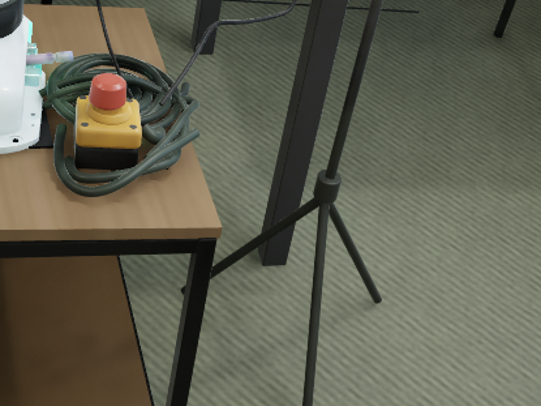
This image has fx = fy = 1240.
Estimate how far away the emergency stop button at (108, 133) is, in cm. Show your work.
Physical span ≈ 11.3 cm
Opposite edges: (108, 73), (108, 169)
Span in pixels = 169 - 73 = 96 px
Distance = focal length · physical span / span in pixels = 1240 · 11.3 / 96 = 146.0 cm
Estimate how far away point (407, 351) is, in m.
2.124
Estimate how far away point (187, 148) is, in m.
1.527
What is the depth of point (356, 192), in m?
2.450
